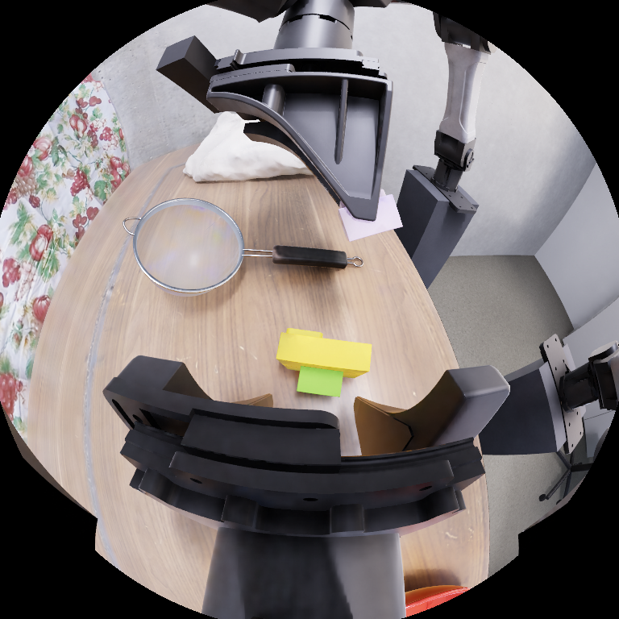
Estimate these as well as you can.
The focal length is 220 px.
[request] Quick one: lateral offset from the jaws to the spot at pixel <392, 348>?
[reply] right 7.9 cm
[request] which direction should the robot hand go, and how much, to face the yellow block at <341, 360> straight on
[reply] right 1.8 cm; up 3.3 cm
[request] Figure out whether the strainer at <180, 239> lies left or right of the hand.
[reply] left
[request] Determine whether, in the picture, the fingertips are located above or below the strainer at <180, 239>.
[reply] below
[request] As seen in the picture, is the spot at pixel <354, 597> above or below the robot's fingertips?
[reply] below
